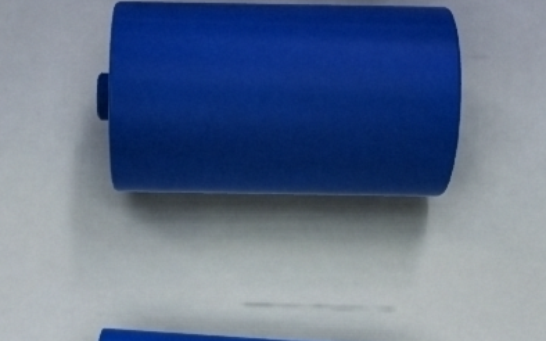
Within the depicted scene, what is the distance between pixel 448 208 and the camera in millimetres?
244

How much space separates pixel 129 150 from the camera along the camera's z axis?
219mm

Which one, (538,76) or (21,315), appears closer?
(21,315)

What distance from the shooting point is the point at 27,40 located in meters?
0.256

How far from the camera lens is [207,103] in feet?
0.711

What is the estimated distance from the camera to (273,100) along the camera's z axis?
0.217 meters

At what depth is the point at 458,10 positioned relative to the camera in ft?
0.871

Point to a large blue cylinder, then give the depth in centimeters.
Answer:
[275, 121], 21.8 centimeters

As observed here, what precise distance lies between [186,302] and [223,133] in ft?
0.109

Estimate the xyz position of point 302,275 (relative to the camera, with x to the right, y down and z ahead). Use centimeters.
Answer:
(0.5, 1.9, 23.6)

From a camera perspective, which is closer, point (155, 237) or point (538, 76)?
point (155, 237)

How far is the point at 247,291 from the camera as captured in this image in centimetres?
23.4

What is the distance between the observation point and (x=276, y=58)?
218 millimetres

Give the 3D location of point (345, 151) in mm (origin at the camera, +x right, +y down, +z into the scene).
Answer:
(12, -3, 221)

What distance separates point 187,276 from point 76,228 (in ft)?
0.072

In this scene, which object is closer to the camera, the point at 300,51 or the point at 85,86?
the point at 300,51

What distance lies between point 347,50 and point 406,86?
11 mm
